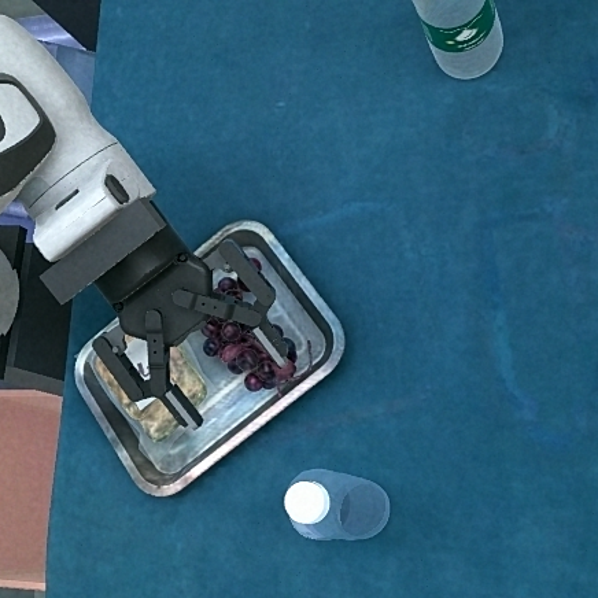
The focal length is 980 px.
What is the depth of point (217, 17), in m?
1.051
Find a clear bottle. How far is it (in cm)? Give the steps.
Pixel: (347, 506)
Opposite edges: (337, 539), (339, 473)
Size in the image = √((339 - 337)² + (539 - 473)²) = 66 px
Actual size ≈ 5.4 cm
Distance from the camera = focal length × actual size / size in the image = 980 × 5.4 / 66 = 80.2 cm
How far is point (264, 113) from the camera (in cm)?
101.0
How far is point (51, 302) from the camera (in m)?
1.128
